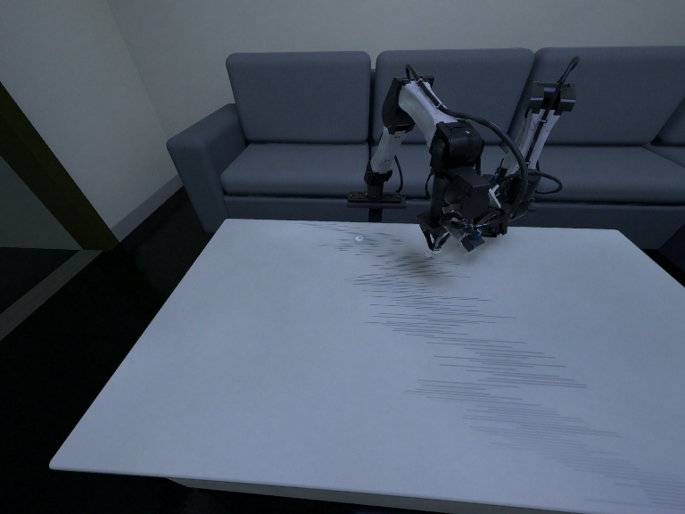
Operator: What distance is there between the surface at (188, 184) and the surface at (390, 7)?
A: 1.43m
B: 2.45m
C: 7.13m
D: 4.18m
Robot: A
Operator: Now determine: the surface at (212, 144) or the surface at (474, 155), which is farther from the camera?
A: the surface at (474, 155)
B: the surface at (212, 144)
Robot: B
Operator: Which is the more faraway one, the surface at (188, 184) or the surface at (38, 443)?
A: the surface at (188, 184)
B: the surface at (38, 443)
Robot: A
Operator: If I'm looking through this camera, how far away is the surface at (574, 15)?
A: 2.63m
B: 1.40m
C: 4.93m
D: 0.75m
Robot: B
Operator: Tell me the distance from the camera to the surface at (361, 131).
A: 2.93m
B: 1.50m
Robot: B
